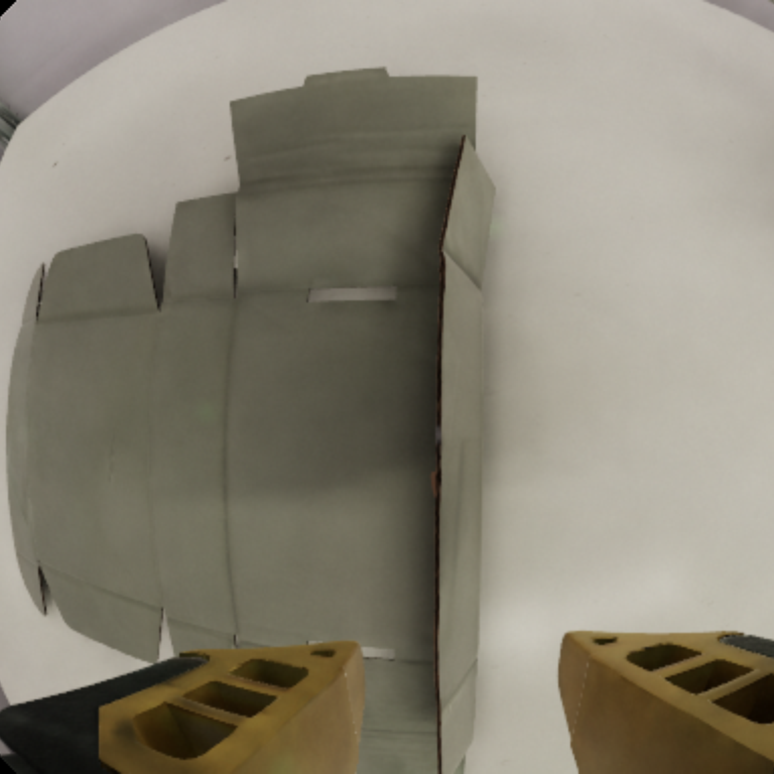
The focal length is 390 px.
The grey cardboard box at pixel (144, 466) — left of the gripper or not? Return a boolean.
true

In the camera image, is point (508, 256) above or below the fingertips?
Above.

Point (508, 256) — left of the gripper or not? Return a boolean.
false

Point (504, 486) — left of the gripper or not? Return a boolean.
false

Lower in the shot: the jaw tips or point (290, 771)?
Point (290, 771).

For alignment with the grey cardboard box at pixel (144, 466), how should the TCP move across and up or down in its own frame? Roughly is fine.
Left: 13 cm and up: 2 cm.

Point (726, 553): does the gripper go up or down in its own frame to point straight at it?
Down.

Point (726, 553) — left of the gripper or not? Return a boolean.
false

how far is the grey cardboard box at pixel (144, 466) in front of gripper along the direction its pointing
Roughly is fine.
6 cm.

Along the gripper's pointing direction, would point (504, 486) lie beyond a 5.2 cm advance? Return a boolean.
true

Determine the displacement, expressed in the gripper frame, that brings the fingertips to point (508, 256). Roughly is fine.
Right: 3 cm, up: 11 cm and forward: 8 cm.

